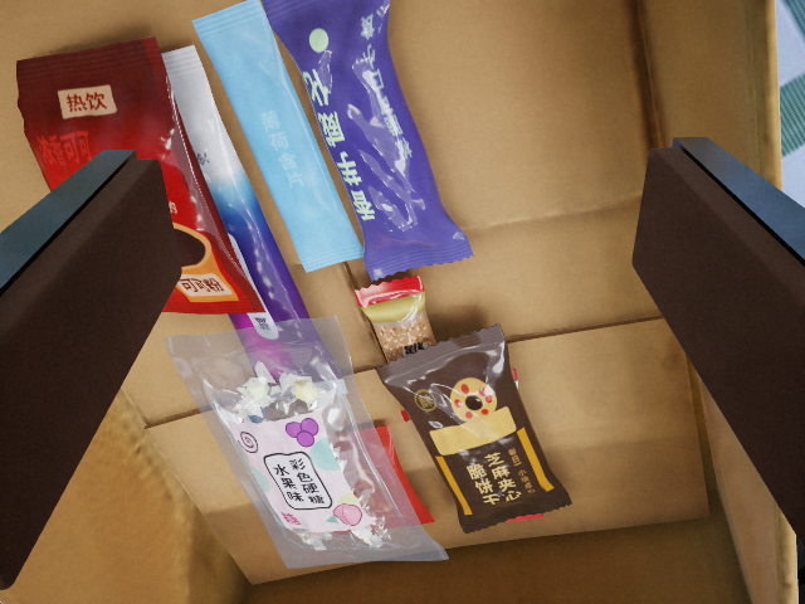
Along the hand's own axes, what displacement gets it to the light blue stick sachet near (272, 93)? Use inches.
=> Left 1.7 inches, down 1.1 inches, forward 6.6 inches.
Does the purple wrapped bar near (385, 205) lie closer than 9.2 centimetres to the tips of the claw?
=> No.
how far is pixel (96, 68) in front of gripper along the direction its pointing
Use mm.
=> 164 millimetres.
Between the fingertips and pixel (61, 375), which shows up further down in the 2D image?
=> Pixel (61, 375).
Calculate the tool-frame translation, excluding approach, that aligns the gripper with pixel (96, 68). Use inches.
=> Left 3.9 inches, down 0.8 inches.
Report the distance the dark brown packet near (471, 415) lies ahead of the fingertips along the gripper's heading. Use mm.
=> 149 millimetres.
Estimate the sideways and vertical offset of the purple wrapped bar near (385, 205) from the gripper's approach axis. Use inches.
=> Left 0.2 inches, down 2.5 inches.
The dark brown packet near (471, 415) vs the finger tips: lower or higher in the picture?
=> Lower.
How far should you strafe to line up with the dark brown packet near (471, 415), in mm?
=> Right 29 millimetres.
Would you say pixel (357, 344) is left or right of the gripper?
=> Left.
